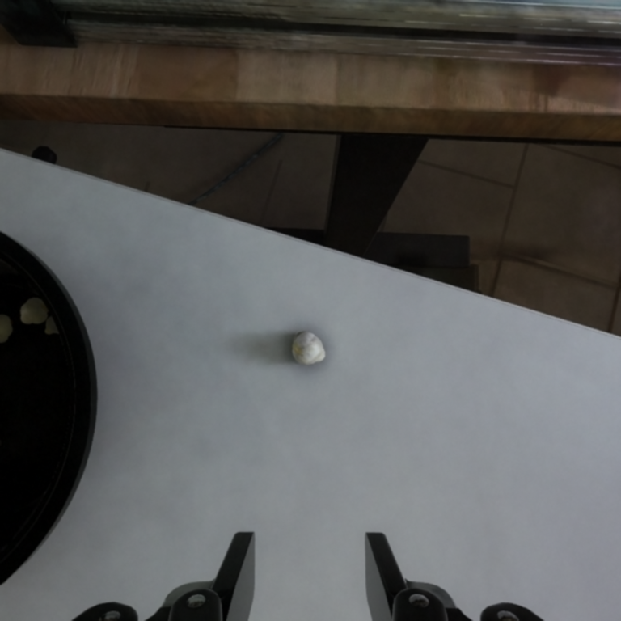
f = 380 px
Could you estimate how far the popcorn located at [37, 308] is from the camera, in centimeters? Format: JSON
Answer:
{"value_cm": 21.0}
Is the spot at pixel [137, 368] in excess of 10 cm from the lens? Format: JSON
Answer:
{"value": true}
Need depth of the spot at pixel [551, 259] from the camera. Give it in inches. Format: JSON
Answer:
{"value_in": 39.5}
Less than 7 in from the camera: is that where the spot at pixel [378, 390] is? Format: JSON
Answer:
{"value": false}
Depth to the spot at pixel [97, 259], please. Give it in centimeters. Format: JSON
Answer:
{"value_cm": 22.8}
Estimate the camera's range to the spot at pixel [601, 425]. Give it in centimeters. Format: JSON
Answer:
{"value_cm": 21.9}
